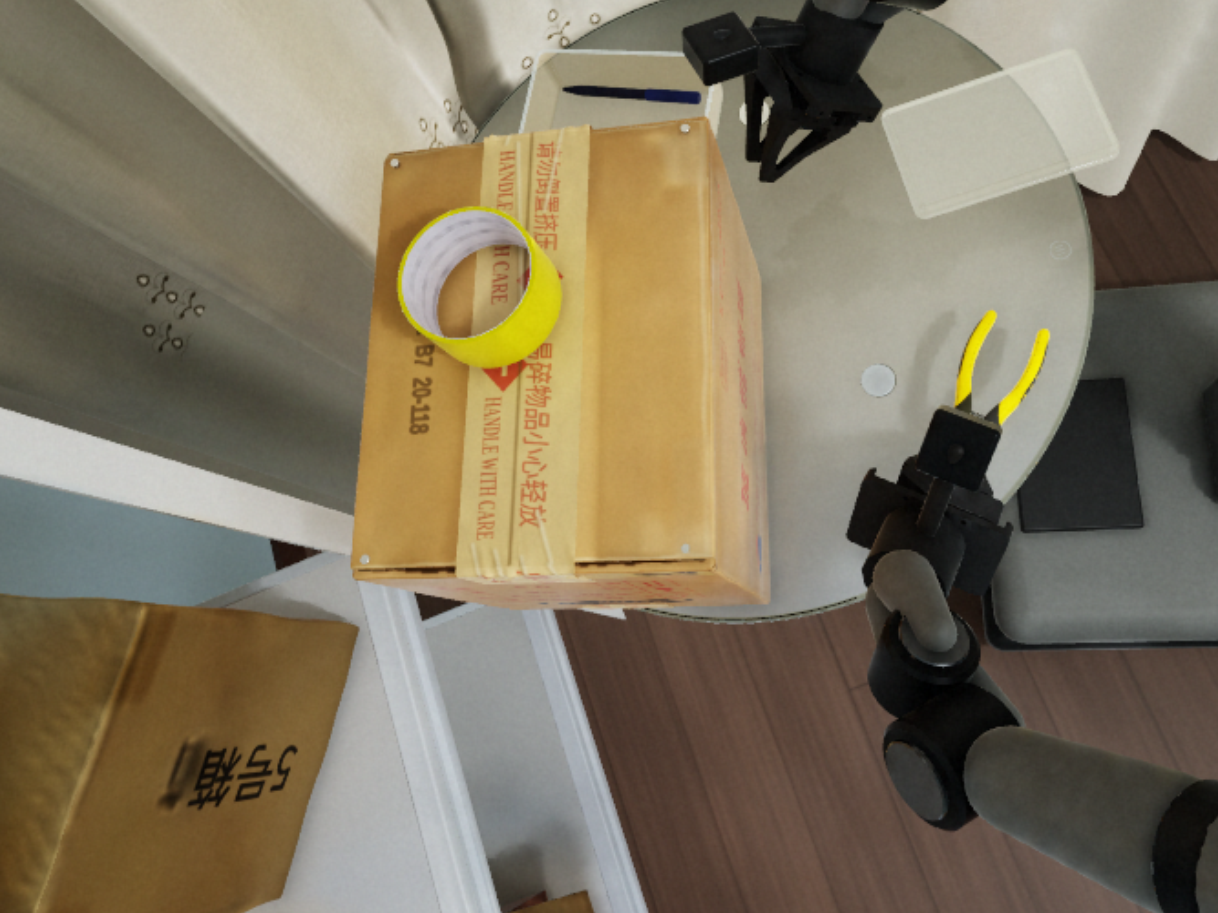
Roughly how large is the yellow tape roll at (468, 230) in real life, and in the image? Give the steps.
True size ≈ 9.5 cm
Edges: (421, 230), (538, 346)
Size in pixels = √((538 - 421)² + (346 - 230)²) = 165 px
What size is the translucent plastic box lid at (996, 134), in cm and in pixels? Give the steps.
True size ≈ 17.3 cm
Edges: (898, 167), (1099, 101)
Size in pixels = √((1099 - 898)² + (167 - 101)²) = 212 px
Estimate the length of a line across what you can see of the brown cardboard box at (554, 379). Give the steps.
True size ≈ 32.3 cm
Edges: (548, 129), (561, 609)
Size in pixels = √((561 - 548)² + (609 - 129)²) = 480 px
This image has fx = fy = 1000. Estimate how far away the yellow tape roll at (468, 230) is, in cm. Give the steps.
Depth = focal length × true size / size in pixels = 1000 × 9.5 / 165 = 57.6 cm
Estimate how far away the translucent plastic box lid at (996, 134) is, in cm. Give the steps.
Depth = focal length × true size / size in pixels = 1000 × 17.3 / 212 = 81.6 cm
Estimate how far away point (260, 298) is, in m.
0.972
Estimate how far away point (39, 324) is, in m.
0.880
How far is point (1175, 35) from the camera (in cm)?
116.3
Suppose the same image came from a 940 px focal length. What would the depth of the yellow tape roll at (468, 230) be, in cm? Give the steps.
Depth = focal length × true size / size in pixels = 940 × 9.5 / 165 = 54.1 cm
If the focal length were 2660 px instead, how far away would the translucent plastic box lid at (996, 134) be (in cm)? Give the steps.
Depth = focal length × true size / size in pixels = 2660 × 17.3 / 212 = 217.1 cm
